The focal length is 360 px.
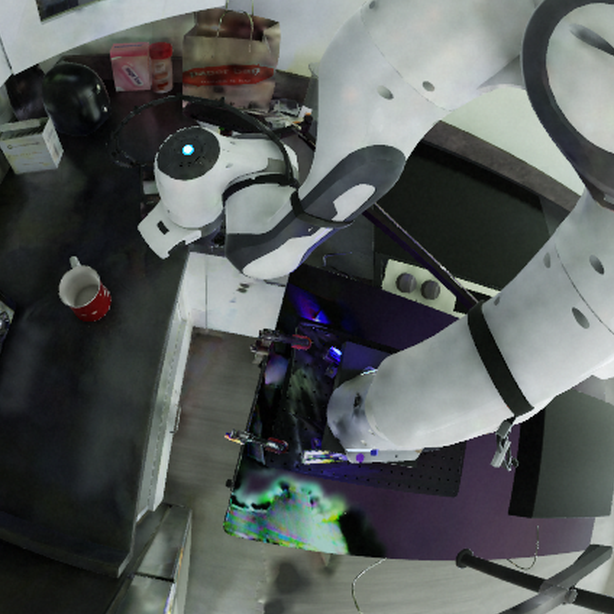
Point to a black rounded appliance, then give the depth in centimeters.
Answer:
(84, 100), 74.5 centimeters

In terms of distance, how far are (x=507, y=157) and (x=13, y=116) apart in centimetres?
166.1

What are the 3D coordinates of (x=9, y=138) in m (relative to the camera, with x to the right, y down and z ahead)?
(-0.746, -0.459, 0.642)

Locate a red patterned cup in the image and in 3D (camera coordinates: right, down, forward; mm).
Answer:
(94, 303), at (-421, -13, 640)

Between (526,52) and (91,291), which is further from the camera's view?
(91,291)

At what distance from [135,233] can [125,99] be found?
1.793 feet

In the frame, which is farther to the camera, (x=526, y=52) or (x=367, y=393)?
(x=367, y=393)

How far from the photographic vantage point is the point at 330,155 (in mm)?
273

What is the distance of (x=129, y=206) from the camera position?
80.7cm

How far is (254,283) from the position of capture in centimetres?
104.1

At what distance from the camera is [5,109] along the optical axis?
2.178 ft

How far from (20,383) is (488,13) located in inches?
35.97

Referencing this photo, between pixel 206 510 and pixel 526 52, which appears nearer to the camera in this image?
pixel 526 52

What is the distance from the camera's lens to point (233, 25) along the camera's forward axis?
74.1 cm

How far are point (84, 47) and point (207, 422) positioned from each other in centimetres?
155.0

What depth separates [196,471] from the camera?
54.64 inches

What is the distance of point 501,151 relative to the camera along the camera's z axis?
45.31 inches

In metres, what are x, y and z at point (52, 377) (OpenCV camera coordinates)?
(-0.534, 0.143, 0.625)

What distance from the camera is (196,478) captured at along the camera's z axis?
4.516 feet
